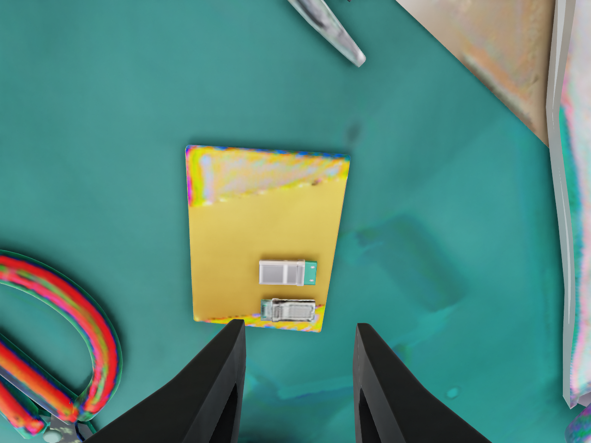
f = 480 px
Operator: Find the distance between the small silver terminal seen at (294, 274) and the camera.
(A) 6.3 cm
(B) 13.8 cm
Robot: B
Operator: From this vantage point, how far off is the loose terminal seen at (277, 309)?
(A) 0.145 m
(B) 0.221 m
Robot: A
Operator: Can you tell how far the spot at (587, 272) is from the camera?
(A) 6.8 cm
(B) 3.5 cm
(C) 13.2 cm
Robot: C
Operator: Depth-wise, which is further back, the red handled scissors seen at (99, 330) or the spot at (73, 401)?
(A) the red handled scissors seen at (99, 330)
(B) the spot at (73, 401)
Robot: B
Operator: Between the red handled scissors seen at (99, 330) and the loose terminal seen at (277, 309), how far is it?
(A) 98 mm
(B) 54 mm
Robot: B
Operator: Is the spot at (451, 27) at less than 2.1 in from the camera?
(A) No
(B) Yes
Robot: A
